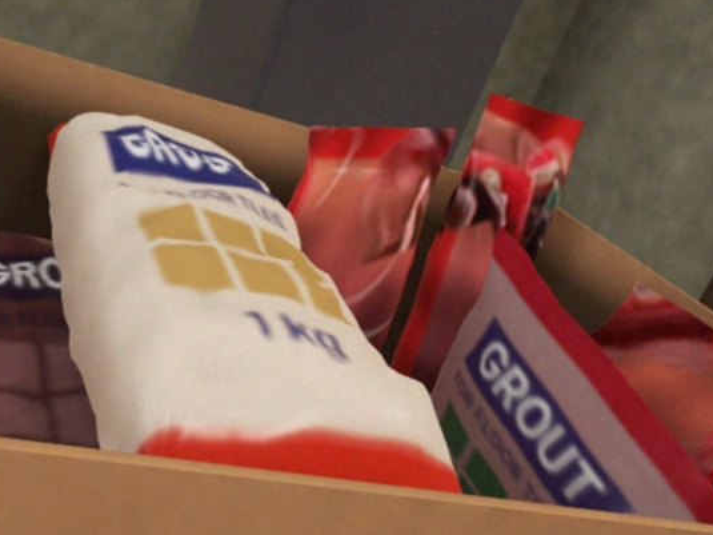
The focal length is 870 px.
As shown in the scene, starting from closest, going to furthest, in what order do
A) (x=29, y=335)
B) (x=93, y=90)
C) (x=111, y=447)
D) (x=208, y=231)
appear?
(x=111, y=447)
(x=208, y=231)
(x=29, y=335)
(x=93, y=90)

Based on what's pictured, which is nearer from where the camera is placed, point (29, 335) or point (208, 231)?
point (208, 231)

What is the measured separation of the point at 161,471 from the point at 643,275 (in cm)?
41.2

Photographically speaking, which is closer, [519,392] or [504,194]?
[519,392]

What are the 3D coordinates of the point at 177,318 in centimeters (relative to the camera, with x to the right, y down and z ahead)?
(-5.9, 1.7, 28.5)

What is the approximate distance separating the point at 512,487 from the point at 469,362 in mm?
69

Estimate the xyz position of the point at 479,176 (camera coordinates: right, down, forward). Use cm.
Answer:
(7.1, -5.3, 51.2)

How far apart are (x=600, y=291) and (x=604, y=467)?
7.73 inches

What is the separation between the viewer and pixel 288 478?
0.227 m

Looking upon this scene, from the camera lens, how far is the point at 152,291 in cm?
29.9

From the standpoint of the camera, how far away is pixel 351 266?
50.1cm

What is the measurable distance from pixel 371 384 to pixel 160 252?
0.095 meters

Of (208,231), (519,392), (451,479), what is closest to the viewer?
(451,479)

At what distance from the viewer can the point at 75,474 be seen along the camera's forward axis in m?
0.203

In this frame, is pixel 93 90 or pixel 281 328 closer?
pixel 281 328

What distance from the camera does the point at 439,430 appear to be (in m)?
0.311

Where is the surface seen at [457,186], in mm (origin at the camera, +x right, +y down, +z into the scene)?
(60, -49, 523)

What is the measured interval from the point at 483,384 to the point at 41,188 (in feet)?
0.916

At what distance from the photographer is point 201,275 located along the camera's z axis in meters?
0.315

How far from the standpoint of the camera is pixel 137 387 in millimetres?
267

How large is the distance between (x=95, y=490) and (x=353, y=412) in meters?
0.102

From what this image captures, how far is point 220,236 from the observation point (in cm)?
35.1

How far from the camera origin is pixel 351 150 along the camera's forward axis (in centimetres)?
49.4
